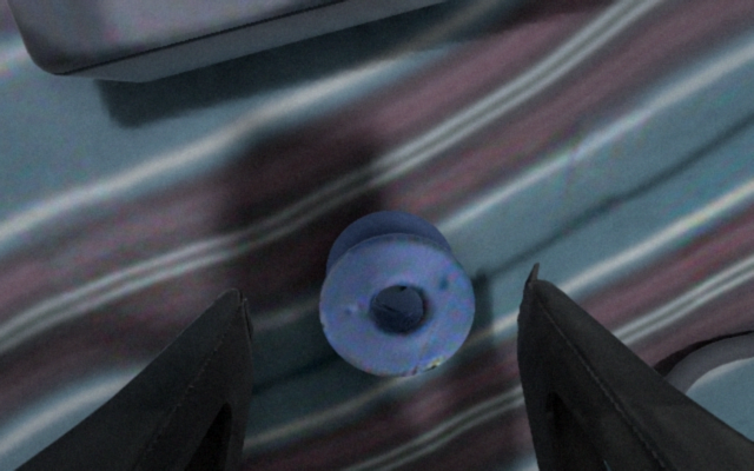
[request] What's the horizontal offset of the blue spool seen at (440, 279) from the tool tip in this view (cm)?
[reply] 1.0 cm to the right.
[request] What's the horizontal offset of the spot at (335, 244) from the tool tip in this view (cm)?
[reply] 1.1 cm to the left.
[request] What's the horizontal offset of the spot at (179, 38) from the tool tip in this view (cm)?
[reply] 3.0 cm to the left.
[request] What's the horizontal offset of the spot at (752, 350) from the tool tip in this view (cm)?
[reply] 8.6 cm to the right.
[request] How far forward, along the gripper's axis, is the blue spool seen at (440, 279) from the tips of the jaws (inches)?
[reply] Roughly 0.3 in.
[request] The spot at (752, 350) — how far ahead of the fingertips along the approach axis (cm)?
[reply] Roughly 1.2 cm.
